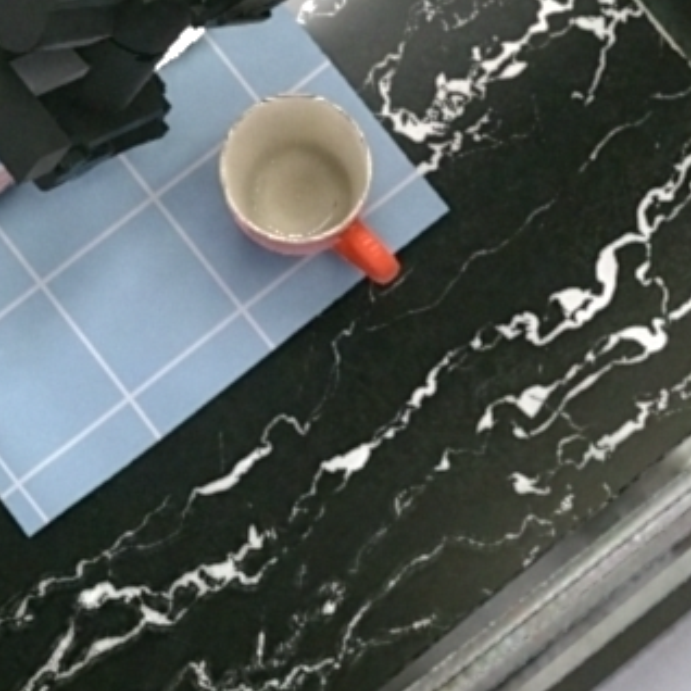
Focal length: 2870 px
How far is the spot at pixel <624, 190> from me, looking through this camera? About 1.66 m
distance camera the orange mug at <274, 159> About 1.65 m
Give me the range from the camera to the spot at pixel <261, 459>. About 1.64 m
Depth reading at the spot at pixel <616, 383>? About 1.65 m
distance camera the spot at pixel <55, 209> About 1.66 m
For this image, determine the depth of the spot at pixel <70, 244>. About 1.66 m
